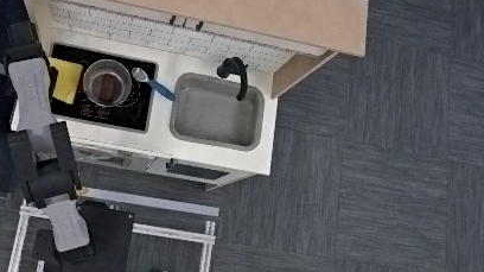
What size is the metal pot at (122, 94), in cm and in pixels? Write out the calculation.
Actual size ≈ 12.0 cm
Edges: (83, 83), (131, 83)
Size in pixels = 131 - 83 = 48 px
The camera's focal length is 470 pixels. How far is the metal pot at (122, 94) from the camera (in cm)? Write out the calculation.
Depth = focal length * actual size / size in pixels = 470 * 12.0 / 48 = 117.5 cm
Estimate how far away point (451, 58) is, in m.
2.21
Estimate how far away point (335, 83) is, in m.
2.08
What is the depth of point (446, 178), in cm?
207.7
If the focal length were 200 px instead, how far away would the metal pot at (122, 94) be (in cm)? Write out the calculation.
Depth = focal length * actual size / size in pixels = 200 * 12.0 / 48 = 50.0 cm
